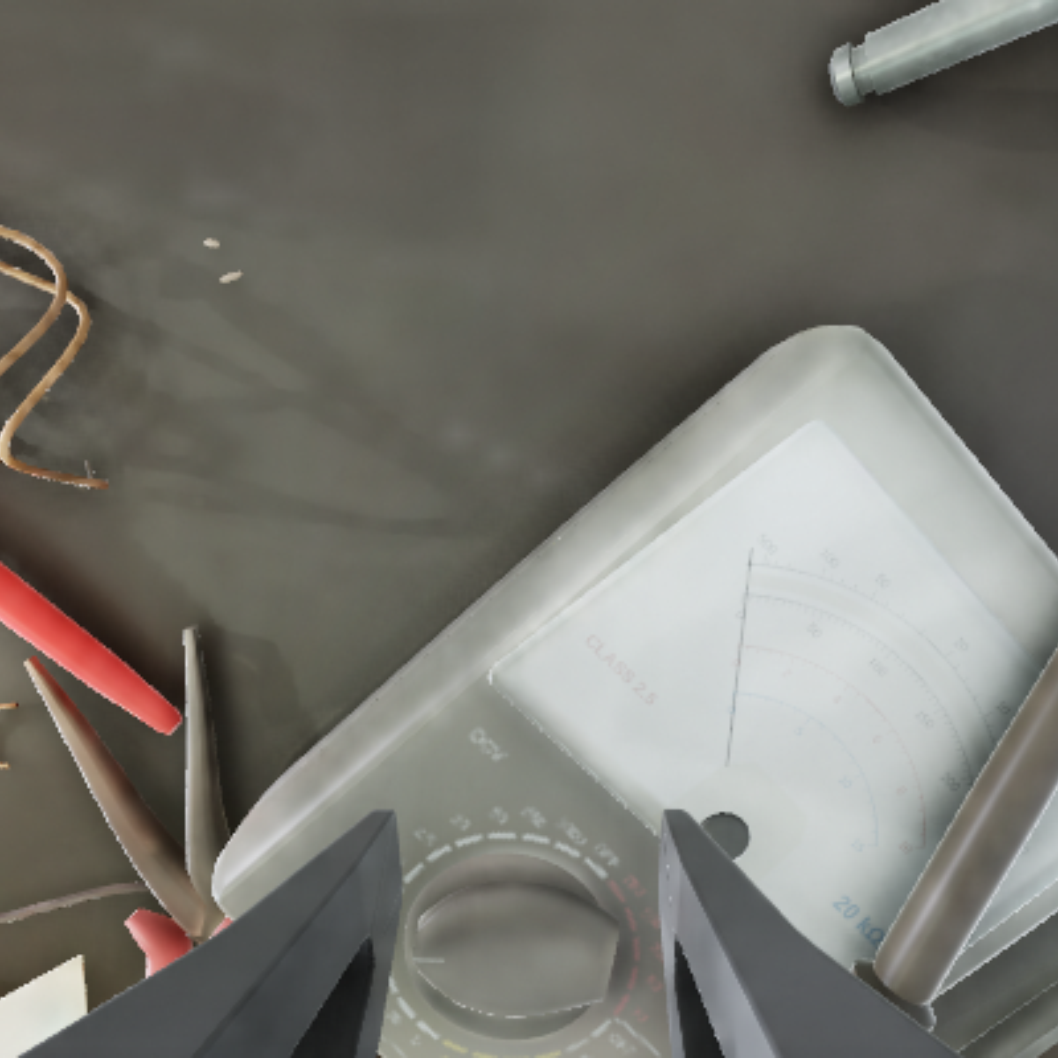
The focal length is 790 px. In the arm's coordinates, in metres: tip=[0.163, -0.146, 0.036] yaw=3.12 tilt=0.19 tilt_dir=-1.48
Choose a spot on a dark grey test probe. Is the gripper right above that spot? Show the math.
Dark grey test probe: pixel (990, 815)
Going straight down, the gripper lands at: (543, 747)
Gap right in the image ≈ 0.069 m
Gap up in the image ≈ -0.006 m
Image right, in the arm's axes = (cos(yaw), sin(yaw)) = (cos(3.12), sin(3.12)) = (-1.000, 0.022)
Image up, in the arm's axes = (-sin(yaw), cos(yaw)) = (-0.022, -1.000)
Move = gap right × image right + gap up × image up = 0.069 × (-1.000, 0.022) + (-0.006) × (-0.022, -1.000) = (-0.069, 0.008) m
Target = tip + move = (0.163, -0.146) + (-0.069, 0.008) = (0.094, -0.138) m
Distance to move = √((-0.069)² + 0.008²) = 0.069 m
Lined up (within 0.02 m)? 0.069 ≥ 0.02, so no
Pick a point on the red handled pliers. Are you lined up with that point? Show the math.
Red handled pliers: pixel (133, 823)
Going straight down, the gripper lands at: (543, 747)
Gap right in the image ≈ -0.092 m
Gap up in the image ≈ -0.034 m
Image right, in the arm's axes = (cos(yaw), sin(yaw)) = (cos(3.12), sin(3.12)) = (-1.000, 0.022)
Image up, in the arm's axes = (-sin(yaw), cos(yaw)) = (-0.022, -1.000)
Move = gap right × image right + gap up × image up = -0.092 × (-1.000, 0.022) + (-0.034) × (-0.022, -1.000) = (0.093, 0.032) m
Target = tip + move = (0.163, -0.146) + (0.093, 0.032) = (0.256, -0.114) m
Distance to move = √(0.093² + 0.032²) = 0.098 m
Lined up (within 0.02 m)? 0.098 ≥ 0.02, so no
